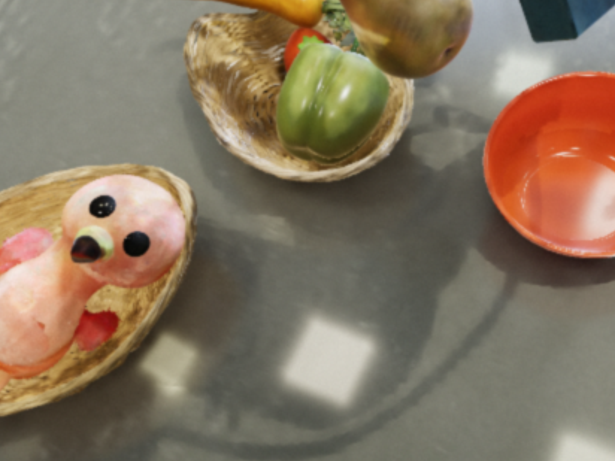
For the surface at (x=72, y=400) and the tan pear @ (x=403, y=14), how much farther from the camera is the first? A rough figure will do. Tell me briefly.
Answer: About 10 cm.
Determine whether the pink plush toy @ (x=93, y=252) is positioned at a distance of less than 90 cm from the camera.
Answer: Yes
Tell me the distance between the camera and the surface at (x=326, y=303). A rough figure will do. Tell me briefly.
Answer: I'd estimate 50 cm.
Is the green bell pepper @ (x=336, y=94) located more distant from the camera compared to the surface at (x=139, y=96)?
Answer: No
